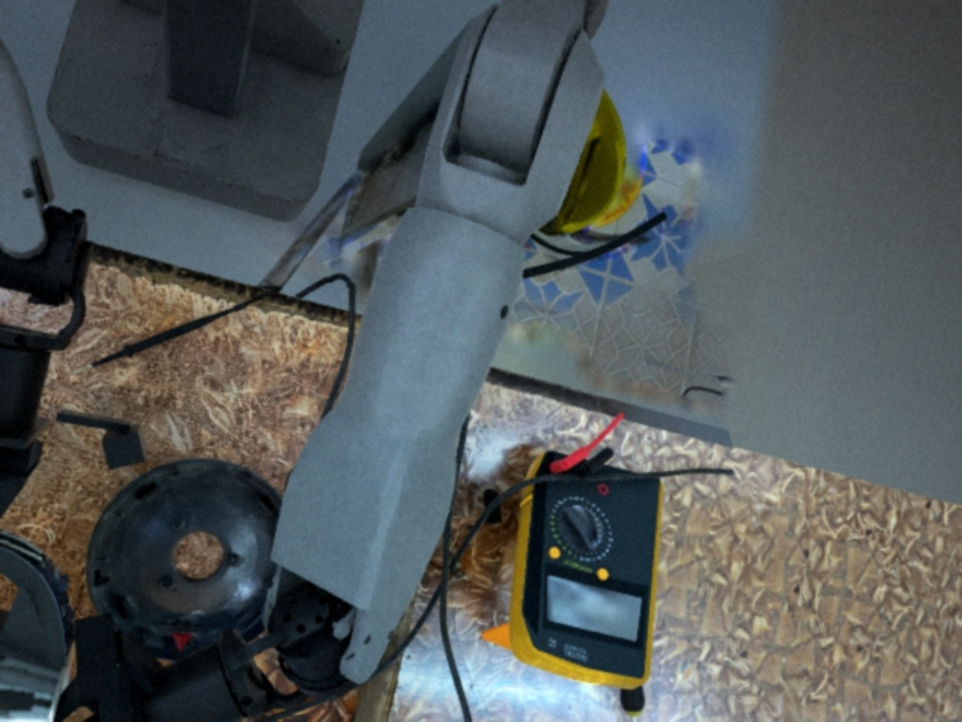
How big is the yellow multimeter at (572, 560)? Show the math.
True span ≈ 17.7 cm
Edge pixels: (564, 676), (578, 481)
Span in the image = √((578 − 564)² + (676 − 481)²) = 196 px
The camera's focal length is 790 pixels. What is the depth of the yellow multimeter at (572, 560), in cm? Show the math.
Distance from the camera = focal length × true span / span in the image = 790 × 17.7 / 196 = 71.3 cm
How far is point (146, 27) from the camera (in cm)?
148.2
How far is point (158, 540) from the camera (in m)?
0.661
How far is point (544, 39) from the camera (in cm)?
53.9
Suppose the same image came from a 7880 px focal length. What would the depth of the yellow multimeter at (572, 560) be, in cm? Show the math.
Distance from the camera = focal length × true span / span in the image = 7880 × 17.7 / 196 = 711.6 cm
